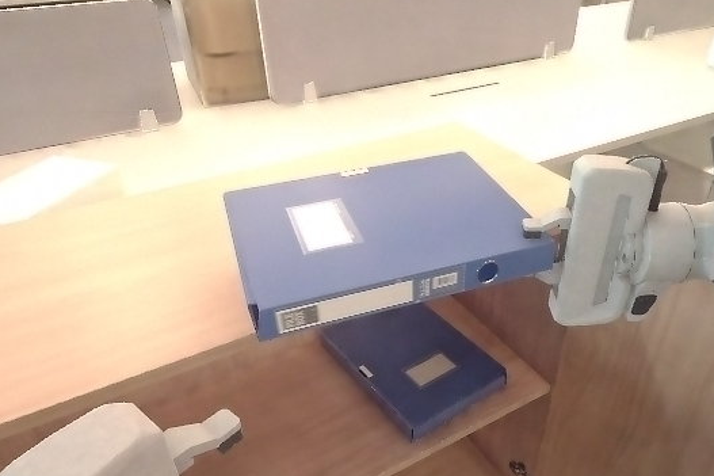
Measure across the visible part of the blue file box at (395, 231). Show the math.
Actual size ≈ 31.5 cm
Endpoints: (238, 268), (518, 203)
Size in the image = √((518 − 238)² + (268 − 203)²) = 287 px
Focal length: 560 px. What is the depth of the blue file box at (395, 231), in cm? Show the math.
Distance = focal length × actual size ÷ size in the image = 560 × 31.5 ÷ 287 = 61.5 cm
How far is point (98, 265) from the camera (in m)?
0.714
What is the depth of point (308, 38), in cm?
158.2
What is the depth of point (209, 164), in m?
1.316
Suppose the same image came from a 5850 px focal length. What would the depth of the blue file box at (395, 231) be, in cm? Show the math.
Distance = focal length × actual size ÷ size in the image = 5850 × 31.5 ÷ 287 = 642.1 cm
